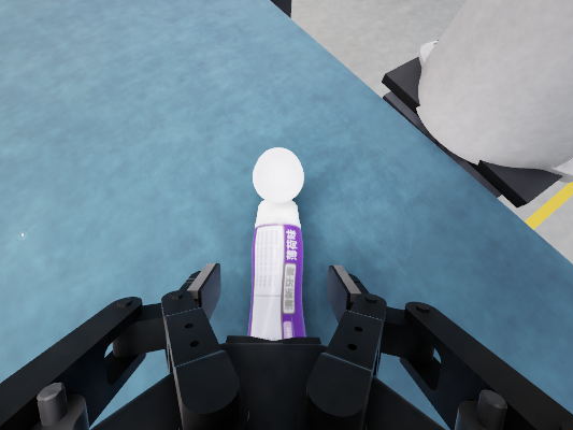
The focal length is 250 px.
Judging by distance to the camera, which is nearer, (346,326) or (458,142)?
(346,326)

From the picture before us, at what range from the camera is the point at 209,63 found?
0.851 ft

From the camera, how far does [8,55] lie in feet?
0.827

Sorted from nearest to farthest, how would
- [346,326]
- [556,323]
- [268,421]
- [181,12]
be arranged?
[268,421], [346,326], [556,323], [181,12]

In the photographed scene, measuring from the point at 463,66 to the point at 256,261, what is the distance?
0.220 metres

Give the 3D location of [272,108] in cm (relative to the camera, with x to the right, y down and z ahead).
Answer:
(-1.5, -10.5, 24.1)

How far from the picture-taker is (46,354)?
0.067m

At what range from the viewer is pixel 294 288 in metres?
0.152

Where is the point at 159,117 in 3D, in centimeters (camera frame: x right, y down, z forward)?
(-12.3, -9.4, 23.1)

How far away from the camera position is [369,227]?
0.201 meters

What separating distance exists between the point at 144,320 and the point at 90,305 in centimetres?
11.7

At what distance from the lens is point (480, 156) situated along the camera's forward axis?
0.219m

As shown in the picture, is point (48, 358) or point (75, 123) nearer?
point (48, 358)

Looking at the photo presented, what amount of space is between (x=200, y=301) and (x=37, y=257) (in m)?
0.167

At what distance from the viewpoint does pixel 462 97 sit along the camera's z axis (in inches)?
8.05

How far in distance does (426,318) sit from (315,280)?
0.096 m

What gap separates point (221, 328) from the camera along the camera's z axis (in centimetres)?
16.9

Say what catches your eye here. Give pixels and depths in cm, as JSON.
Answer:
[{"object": "purple toothpaste tube", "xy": [286, 314], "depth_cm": 14.5}]
